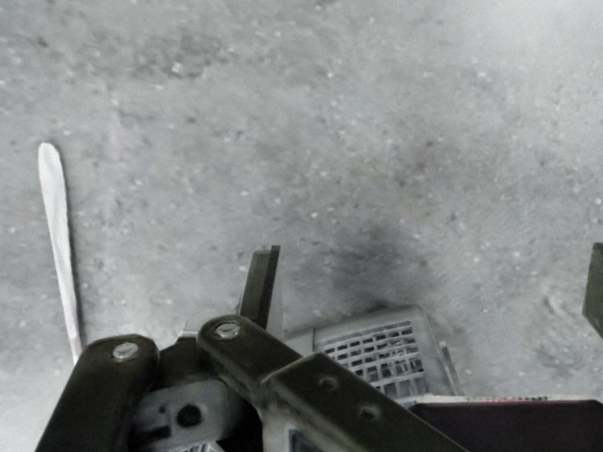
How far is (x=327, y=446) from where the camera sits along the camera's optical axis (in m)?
0.08

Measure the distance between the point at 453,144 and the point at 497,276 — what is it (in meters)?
0.08

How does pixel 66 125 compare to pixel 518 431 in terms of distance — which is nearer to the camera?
pixel 518 431

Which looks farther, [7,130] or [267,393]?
[7,130]

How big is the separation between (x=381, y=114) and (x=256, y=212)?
0.08 meters

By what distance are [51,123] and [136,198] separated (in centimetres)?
5.4

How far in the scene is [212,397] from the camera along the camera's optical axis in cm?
11.1

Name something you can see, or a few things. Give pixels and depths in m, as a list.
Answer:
- silver fork (57, 184): 0.299 m

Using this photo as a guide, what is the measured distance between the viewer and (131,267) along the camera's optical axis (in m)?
0.32

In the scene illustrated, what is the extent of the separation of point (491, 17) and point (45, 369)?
311 mm

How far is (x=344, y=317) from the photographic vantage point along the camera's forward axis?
12.94 inches

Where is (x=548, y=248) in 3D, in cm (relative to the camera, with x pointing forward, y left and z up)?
(30.8, -13.5, -1.2)

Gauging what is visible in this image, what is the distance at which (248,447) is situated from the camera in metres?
0.12

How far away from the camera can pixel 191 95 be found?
282 millimetres

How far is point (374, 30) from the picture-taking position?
266 millimetres

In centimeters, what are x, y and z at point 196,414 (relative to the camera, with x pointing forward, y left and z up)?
(11.2, 2.0, -3.6)

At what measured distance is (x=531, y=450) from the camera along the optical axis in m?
0.09

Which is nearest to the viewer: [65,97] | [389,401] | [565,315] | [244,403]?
[389,401]
